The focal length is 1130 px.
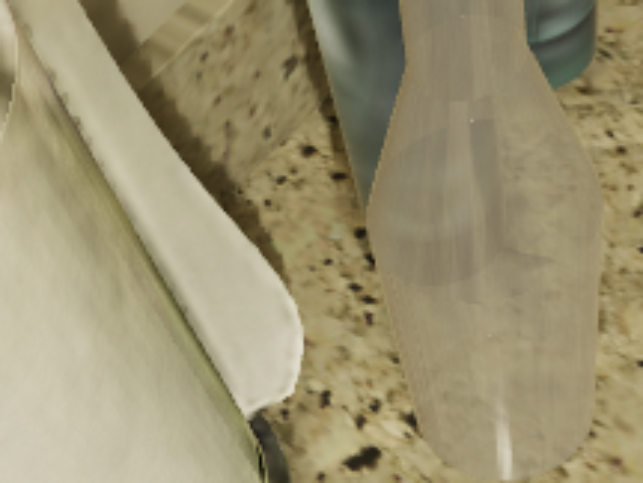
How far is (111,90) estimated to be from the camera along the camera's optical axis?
0.347 metres

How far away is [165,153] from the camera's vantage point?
377mm

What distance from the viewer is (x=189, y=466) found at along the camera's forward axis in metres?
0.405

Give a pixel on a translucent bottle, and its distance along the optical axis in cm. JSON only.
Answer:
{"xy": [456, 180], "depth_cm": 36.2}

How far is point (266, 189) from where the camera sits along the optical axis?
62.7 centimetres

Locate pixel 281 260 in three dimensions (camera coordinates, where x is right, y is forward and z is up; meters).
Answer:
(-0.022, 0.598, -0.010)

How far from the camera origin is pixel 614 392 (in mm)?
525

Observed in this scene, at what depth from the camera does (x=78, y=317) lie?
0.316 meters

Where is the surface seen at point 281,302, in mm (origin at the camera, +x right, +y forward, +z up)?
(-17, 469, -25)

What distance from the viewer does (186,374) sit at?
40.0cm

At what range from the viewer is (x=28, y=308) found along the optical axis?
0.292m
